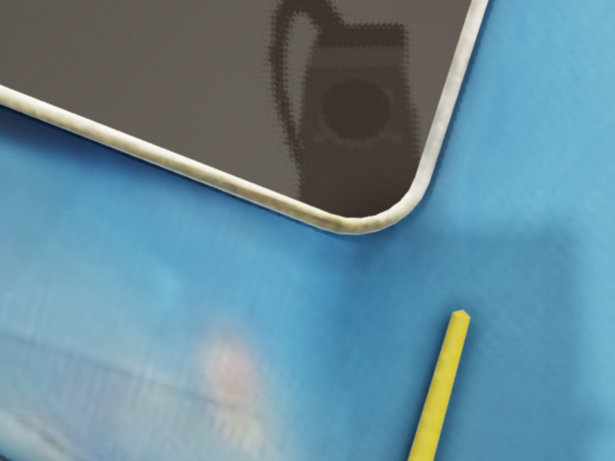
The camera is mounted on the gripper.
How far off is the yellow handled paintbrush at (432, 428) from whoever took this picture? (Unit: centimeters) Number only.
13.3
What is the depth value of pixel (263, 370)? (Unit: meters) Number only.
0.139
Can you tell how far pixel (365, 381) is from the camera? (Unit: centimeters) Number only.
13.8
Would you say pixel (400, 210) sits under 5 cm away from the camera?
nope
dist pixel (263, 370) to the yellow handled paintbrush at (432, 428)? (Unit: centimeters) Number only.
3.1
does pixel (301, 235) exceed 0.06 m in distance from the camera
yep
